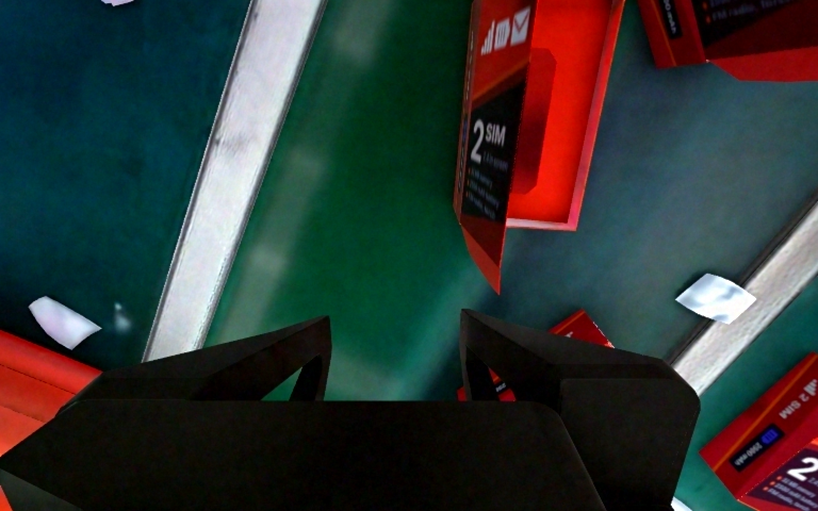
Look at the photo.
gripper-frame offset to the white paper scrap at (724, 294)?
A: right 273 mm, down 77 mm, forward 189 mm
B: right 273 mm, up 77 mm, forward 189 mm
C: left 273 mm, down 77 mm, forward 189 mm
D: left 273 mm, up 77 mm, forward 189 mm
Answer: A: right 273 mm, down 77 mm, forward 189 mm
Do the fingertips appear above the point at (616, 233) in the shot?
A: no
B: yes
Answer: A: no
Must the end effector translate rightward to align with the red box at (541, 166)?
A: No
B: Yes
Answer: B: Yes
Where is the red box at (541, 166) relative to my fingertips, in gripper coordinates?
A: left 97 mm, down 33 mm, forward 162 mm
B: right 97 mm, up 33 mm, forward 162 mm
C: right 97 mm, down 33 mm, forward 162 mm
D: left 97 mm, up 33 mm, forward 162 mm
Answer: B: right 97 mm, up 33 mm, forward 162 mm
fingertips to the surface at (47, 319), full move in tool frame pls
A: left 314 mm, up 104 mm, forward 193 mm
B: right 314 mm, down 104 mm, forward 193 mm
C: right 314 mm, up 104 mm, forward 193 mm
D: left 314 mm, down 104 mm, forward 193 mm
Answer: D: left 314 mm, down 104 mm, forward 193 mm
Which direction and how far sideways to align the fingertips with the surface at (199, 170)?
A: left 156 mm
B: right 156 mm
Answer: A: left 156 mm
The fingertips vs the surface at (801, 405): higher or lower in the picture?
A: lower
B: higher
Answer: B: higher
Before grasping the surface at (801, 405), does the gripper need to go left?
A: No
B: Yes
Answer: A: No
